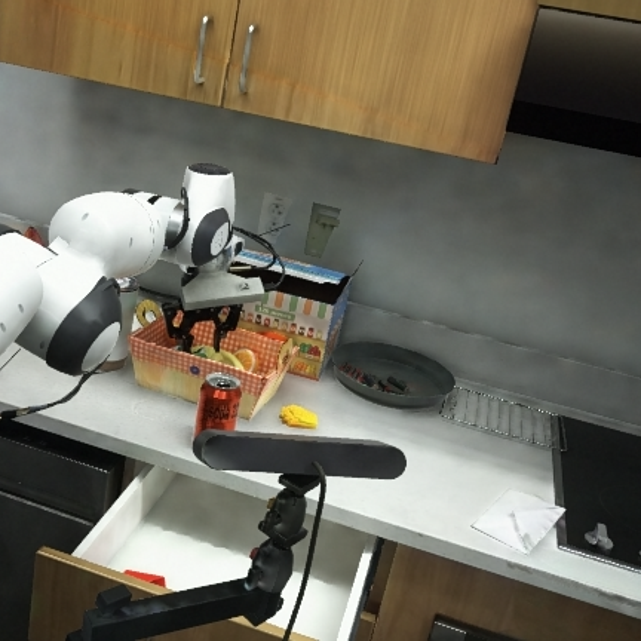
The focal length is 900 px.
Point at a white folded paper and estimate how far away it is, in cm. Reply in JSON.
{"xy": [511, 512], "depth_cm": 140.3}
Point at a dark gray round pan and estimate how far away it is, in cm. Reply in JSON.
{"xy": [365, 358], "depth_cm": 187.8}
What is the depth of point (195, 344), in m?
1.713
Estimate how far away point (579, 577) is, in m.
1.273
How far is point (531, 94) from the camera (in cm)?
113.9
